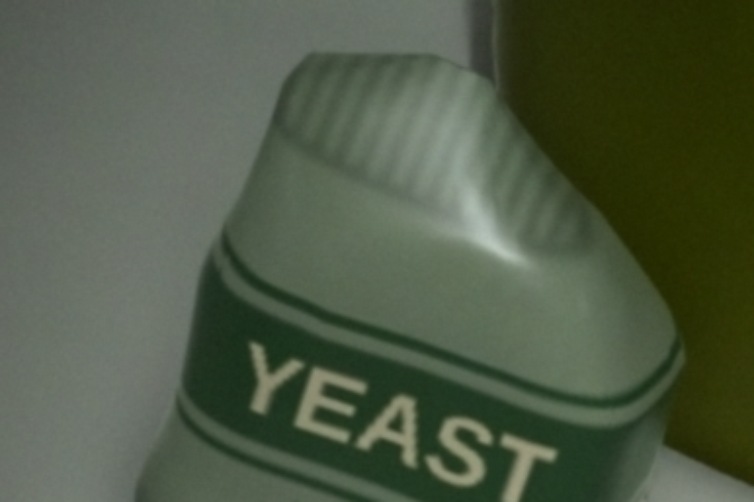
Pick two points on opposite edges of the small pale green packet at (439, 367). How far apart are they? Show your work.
Actual size ≈ 5.3 cm
Endpoints: (199, 274), (658, 452)
Size in the image = √((658 - 199)² + (452 - 274)²) = 492 px
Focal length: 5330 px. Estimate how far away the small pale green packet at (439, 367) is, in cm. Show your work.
Distance = focal length × actual size / size in the image = 5330 × 5.3 / 492 = 57.4 cm
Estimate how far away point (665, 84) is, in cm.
59.6
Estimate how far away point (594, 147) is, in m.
0.604
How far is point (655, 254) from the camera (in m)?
0.606
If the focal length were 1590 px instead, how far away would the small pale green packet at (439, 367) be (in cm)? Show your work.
Distance = focal length × actual size / size in the image = 1590 × 5.3 / 492 = 17.1 cm
